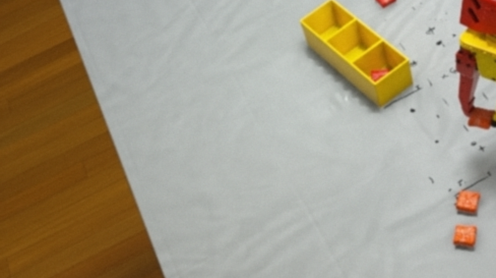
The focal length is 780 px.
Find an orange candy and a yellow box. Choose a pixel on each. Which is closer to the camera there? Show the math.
Orange candy: pixel (482, 121), depth ≈ 75.8 cm
Yellow box: pixel (348, 39), depth ≈ 91.3 cm
Compare the depths: 75.8 < 91.3
Answer: orange candy
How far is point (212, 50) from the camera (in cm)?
98.3
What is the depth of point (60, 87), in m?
2.12
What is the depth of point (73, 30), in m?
1.06
